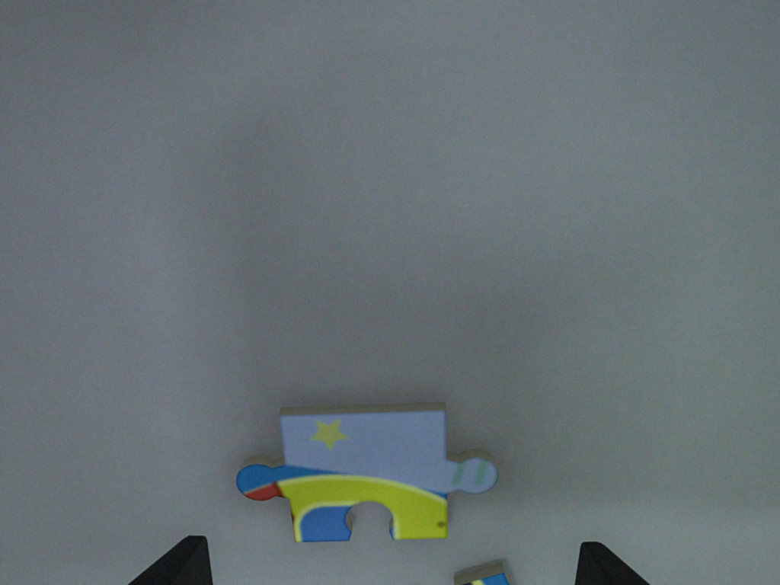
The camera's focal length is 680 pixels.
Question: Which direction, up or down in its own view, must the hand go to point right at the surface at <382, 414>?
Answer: up

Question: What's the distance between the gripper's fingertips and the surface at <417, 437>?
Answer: 2.2 cm

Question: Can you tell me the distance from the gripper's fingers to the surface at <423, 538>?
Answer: 2.2 cm

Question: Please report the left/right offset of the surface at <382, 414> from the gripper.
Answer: left: 0.2 cm

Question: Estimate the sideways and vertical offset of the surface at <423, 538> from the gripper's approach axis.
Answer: right: 0.5 cm and down: 1.1 cm

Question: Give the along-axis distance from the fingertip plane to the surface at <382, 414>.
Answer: 1.8 cm

